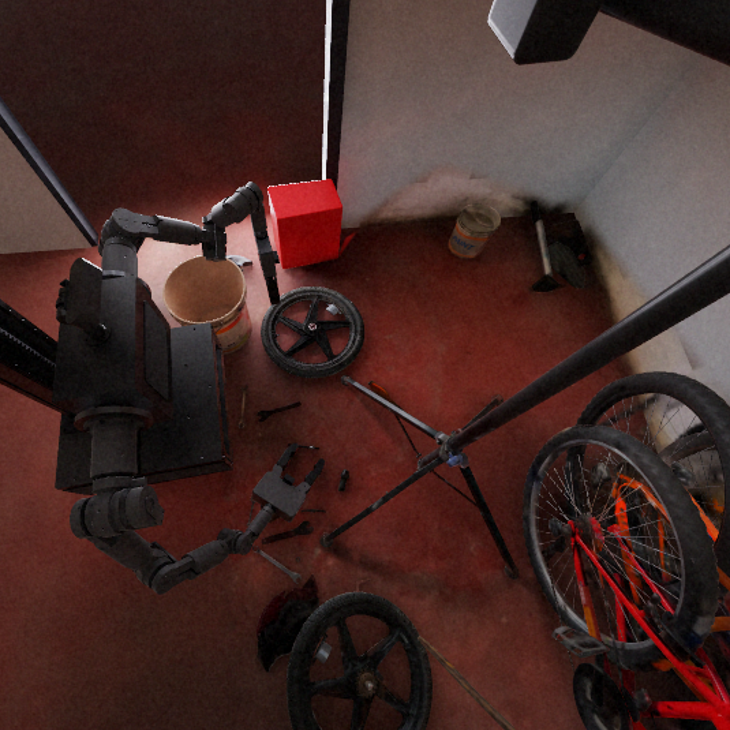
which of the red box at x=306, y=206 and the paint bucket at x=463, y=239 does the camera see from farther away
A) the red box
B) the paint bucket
B
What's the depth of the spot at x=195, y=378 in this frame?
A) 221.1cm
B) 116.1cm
B
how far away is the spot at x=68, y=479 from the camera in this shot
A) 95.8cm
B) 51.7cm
A
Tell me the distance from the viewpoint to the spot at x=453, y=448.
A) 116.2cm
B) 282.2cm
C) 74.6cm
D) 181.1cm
A
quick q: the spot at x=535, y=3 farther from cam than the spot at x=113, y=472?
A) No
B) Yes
A
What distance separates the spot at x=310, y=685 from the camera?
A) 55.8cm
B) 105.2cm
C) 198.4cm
B
